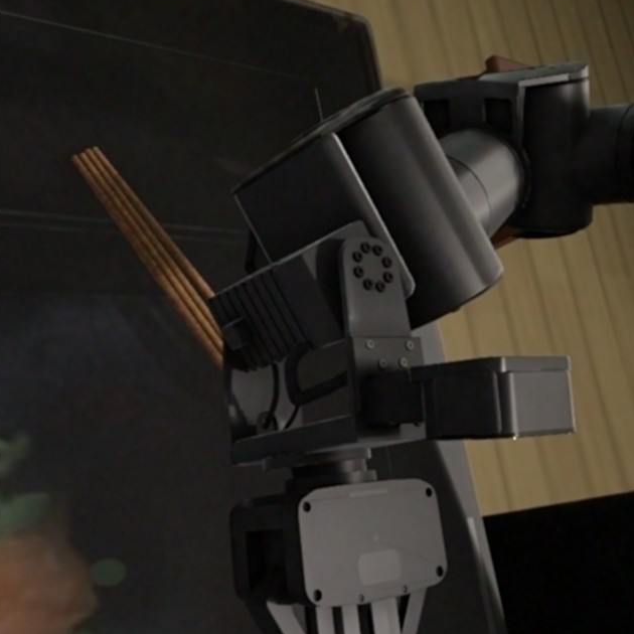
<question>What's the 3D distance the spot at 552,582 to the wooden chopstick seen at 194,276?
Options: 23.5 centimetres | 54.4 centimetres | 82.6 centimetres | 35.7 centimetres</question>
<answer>54.4 centimetres</answer>
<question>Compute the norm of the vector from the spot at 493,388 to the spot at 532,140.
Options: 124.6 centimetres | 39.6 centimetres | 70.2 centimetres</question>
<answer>39.6 centimetres</answer>
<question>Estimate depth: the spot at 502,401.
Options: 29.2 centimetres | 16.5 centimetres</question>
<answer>29.2 centimetres</answer>
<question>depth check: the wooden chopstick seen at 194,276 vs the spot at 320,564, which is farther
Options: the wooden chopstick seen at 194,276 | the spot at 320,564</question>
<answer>the wooden chopstick seen at 194,276</answer>
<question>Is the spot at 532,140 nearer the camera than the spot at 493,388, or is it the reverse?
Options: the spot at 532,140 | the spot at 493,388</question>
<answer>the spot at 493,388</answer>
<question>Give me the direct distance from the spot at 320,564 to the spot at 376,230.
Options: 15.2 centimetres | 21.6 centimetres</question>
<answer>15.2 centimetres</answer>
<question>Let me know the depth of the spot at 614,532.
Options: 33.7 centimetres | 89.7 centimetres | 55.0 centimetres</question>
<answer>89.7 centimetres</answer>
